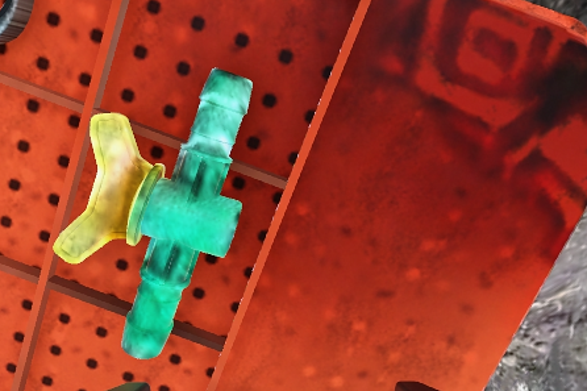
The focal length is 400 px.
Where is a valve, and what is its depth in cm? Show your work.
Pixel: (117, 198)
Opposite edges: (93, 188), (235, 230)
Apparent size = √((235 − 93)² + (230 − 188)²) = 148 px
True size ≈ 4.8 cm
Depth = focal length × true size / apparent size = 400 × 4.8 / 148 = 13.0 cm
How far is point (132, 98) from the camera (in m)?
0.144
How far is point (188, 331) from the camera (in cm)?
15.8
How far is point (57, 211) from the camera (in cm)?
14.9
